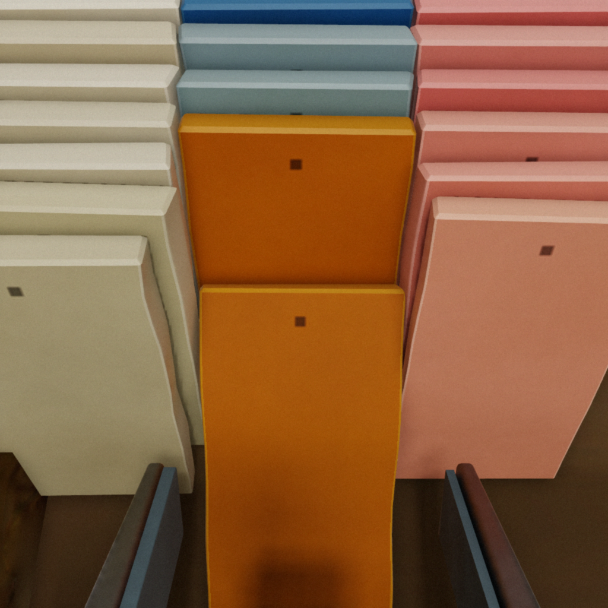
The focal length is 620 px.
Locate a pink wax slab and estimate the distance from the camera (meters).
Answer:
[500, 85], 0.130 meters

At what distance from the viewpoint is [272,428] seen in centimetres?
15.7

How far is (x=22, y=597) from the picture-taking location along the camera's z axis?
0.17 m

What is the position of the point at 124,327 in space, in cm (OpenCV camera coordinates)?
(-3.7, 0.5, 12.9)

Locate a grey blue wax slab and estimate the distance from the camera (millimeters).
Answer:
(200, 88), 130 millimeters

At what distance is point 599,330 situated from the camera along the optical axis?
0.14 m

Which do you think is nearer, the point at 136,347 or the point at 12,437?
the point at 136,347

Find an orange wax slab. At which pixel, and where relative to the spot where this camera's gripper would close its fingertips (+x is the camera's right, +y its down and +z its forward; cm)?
(300, 404), offset (-0.2, -2.4, 0.1)

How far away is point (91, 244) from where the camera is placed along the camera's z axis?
0.12 meters

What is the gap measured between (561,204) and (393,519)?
0.342ft

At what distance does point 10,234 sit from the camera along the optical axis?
122mm

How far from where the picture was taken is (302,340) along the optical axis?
0.15 metres

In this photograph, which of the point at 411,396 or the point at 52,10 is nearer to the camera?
the point at 52,10

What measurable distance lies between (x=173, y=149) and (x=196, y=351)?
5.1 cm

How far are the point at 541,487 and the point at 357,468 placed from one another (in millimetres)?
66

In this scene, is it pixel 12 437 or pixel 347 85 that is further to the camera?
pixel 12 437

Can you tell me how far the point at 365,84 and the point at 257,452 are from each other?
0.09m

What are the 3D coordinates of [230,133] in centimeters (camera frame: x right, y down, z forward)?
(-1.5, -3.5, 12.9)

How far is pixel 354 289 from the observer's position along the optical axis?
0.15 metres

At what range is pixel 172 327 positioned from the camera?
0.472 ft
